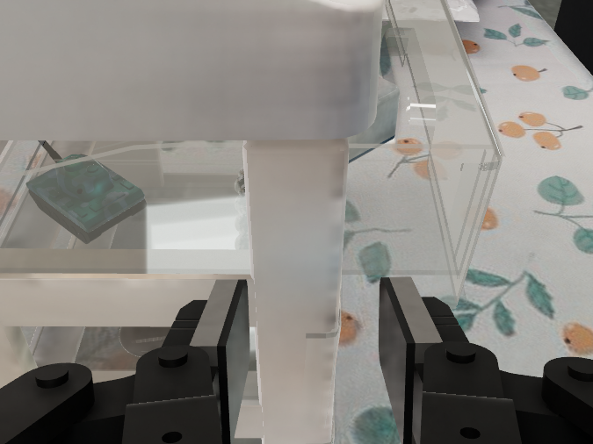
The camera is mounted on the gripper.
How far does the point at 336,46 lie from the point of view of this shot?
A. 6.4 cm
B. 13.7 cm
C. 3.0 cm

B

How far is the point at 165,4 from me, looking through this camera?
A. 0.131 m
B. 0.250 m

A

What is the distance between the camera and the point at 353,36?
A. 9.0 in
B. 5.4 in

B

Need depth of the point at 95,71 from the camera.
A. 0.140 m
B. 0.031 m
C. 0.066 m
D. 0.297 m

A

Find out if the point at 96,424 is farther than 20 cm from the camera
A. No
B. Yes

A

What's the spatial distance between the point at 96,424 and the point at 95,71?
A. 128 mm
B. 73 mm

B

